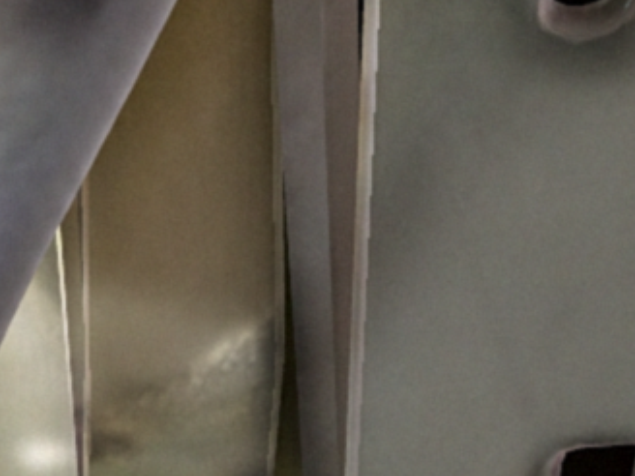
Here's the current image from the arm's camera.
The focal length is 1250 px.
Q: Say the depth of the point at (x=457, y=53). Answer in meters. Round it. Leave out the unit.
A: 0.06
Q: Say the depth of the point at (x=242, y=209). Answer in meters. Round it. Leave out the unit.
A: 0.08
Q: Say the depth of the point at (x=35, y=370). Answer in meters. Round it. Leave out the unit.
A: 0.10
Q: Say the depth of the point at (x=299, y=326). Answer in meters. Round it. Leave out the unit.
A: 0.07
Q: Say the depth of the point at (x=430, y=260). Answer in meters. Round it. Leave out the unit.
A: 0.06
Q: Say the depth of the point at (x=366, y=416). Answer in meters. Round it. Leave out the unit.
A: 0.07
